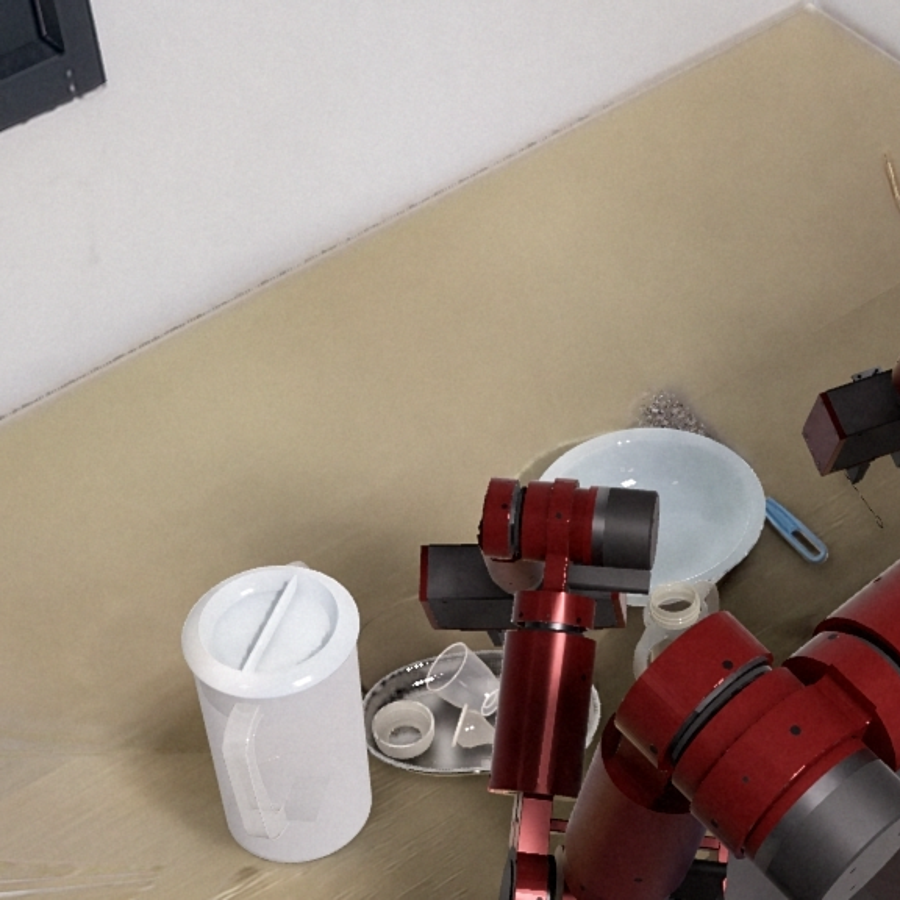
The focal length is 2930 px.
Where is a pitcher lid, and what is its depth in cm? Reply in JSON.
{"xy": [247, 622], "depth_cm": 223.9}
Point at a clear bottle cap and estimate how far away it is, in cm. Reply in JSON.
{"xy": [447, 672], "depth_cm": 241.3}
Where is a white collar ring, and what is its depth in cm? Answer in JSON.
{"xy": [385, 722], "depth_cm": 242.2}
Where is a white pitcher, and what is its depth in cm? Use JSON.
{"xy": [277, 813], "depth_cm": 225.9}
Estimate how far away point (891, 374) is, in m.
2.387
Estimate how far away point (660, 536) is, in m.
2.561
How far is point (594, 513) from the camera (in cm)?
202.3
